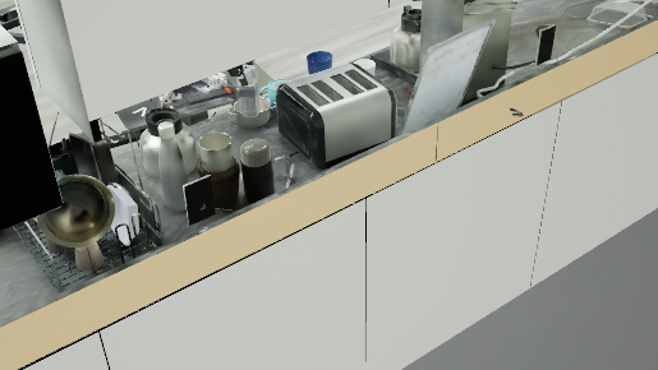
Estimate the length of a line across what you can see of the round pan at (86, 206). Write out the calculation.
True span ≈ 18.1 cm
Edges: (61, 245), (97, 179)
Span in pixels = √((97 − 61)² + (245 − 179)²) = 75 px
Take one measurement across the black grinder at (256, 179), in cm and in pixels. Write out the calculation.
True span ≈ 8.5 cm
Edges: (243, 181), (274, 177)
Span in pixels = √((274 − 243)² + (181 − 177)²) = 31 px
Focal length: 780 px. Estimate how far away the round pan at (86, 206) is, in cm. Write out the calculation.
Depth = focal length × true span / span in pixels = 780 × 18.1 / 75 = 188.2 cm
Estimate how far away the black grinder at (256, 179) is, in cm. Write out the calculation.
Depth = focal length × true span / span in pixels = 780 × 8.5 / 31 = 213.9 cm
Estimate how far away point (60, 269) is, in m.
1.947
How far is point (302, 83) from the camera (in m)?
2.284
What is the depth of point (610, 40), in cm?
252.3
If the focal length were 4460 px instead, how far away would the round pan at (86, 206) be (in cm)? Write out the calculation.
Depth = focal length × true span / span in pixels = 4460 × 18.1 / 75 = 1076.3 cm
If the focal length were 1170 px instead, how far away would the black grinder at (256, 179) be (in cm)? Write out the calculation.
Depth = focal length × true span / span in pixels = 1170 × 8.5 / 31 = 320.8 cm
